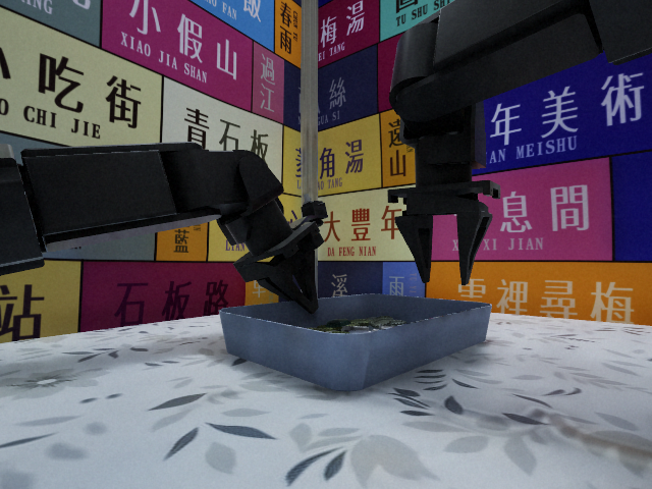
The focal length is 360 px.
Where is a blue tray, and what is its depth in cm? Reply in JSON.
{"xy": [434, 333], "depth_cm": 31.8}
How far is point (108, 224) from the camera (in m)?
0.303
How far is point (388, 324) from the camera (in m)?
0.465
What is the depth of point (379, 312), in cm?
53.0
